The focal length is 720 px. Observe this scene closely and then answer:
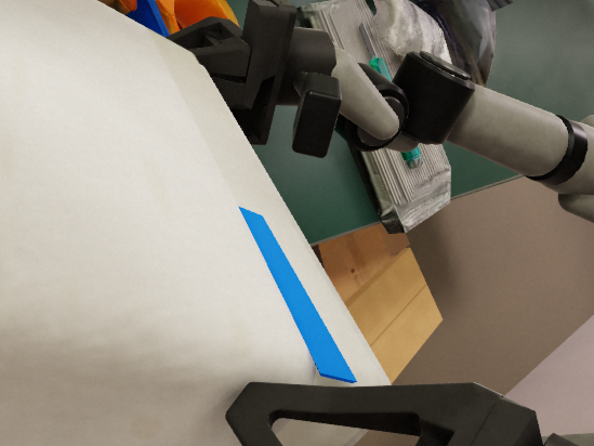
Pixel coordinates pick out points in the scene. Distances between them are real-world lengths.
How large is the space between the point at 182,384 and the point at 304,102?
25.6cm

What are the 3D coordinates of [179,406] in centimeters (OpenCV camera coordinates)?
(-3.7, 5.8, 22.5)

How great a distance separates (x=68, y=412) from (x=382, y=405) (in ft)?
0.299

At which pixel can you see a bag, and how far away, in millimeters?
[393, 25], 920 millimeters

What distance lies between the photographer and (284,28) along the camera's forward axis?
0.482 metres

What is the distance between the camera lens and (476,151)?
25.25 inches

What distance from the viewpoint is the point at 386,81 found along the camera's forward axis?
0.563 metres

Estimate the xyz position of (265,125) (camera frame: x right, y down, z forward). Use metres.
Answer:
(-0.023, -0.070, 0.517)

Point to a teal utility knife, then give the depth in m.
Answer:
(380, 67), 0.909 m

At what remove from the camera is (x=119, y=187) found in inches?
10.10

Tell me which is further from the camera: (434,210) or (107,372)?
(434,210)

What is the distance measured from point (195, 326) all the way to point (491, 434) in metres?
0.091

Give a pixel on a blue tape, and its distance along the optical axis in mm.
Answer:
(268, 244), 302 mm

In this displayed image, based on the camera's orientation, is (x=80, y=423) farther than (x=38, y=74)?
No

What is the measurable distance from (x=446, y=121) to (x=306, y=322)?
0.364 metres

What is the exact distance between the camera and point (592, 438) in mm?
709

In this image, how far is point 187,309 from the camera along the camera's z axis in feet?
0.733

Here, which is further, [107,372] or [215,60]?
[215,60]

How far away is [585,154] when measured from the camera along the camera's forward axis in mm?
674

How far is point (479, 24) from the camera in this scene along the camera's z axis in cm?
106.9
